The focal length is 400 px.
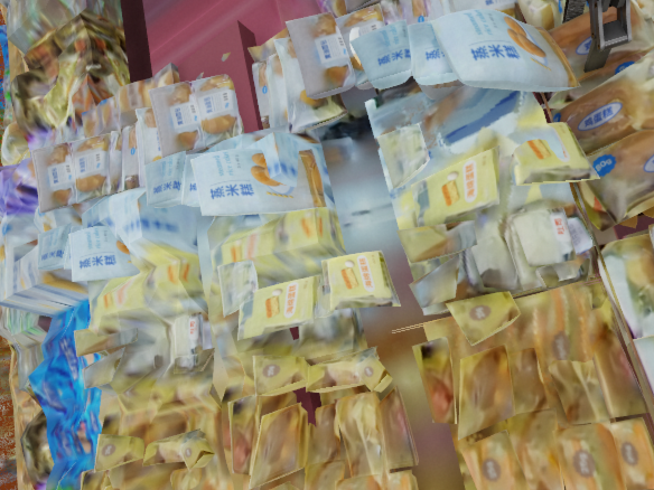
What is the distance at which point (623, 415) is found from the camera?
41.8cm

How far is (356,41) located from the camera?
48.0cm

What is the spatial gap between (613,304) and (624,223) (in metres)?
0.134

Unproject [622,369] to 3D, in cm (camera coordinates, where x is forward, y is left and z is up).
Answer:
(42.9, -34.6, -14.5)

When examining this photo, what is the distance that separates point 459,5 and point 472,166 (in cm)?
25.4

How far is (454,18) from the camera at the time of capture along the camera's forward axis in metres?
0.421

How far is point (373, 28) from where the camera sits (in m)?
0.621

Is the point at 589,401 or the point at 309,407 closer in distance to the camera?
the point at 589,401

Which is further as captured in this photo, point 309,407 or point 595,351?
point 309,407

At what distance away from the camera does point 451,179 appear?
1.561 feet

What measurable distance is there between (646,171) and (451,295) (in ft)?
0.893

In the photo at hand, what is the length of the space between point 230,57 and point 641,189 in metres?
0.666

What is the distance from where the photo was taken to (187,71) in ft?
2.645

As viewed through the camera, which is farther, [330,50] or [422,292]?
[330,50]

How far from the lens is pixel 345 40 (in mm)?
632

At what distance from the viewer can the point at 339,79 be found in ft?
1.981

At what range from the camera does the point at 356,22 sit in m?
0.635

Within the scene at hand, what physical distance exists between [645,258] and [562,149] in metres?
0.170

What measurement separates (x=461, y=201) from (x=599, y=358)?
24.7 centimetres

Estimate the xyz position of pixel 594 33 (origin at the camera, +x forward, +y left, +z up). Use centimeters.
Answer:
(45.9, -31.9, 24.9)

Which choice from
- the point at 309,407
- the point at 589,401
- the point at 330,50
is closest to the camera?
the point at 589,401

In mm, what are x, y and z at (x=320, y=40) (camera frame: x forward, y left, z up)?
(619, 1, 301)

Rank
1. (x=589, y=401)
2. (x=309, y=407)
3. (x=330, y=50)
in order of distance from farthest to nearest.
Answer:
1. (x=330, y=50)
2. (x=309, y=407)
3. (x=589, y=401)
